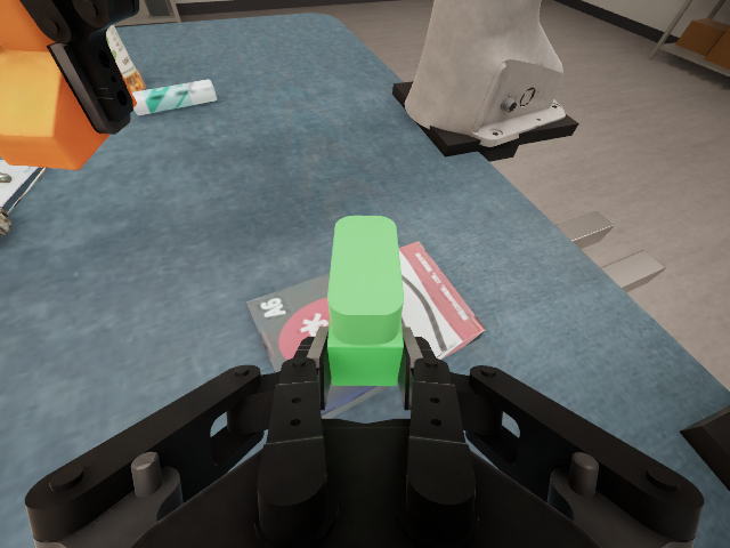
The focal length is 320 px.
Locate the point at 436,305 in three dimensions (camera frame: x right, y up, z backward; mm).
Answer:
(56, -24, -249)

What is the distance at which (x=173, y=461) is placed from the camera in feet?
0.260

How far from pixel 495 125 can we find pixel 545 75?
0.252 ft

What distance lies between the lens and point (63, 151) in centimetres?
13.9

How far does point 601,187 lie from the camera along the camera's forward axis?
63.07 inches

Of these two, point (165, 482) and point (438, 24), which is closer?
point (165, 482)

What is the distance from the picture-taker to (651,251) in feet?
4.439

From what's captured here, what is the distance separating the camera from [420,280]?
263 millimetres

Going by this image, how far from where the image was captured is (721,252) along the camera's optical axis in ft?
4.494

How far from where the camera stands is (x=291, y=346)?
22.3 centimetres

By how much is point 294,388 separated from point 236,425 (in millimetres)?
33

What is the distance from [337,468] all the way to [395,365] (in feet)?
0.238

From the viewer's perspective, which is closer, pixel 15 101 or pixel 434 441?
pixel 434 441

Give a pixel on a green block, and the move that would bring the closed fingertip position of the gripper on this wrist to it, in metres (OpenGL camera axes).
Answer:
(368,257), offset (0.002, 0.044, 0.018)

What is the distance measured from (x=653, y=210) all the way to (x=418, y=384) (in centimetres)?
199.1

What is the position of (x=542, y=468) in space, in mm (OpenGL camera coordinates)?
(46, -51, -84)

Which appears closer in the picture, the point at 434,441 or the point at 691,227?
the point at 434,441

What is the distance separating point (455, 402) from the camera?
0.272 ft
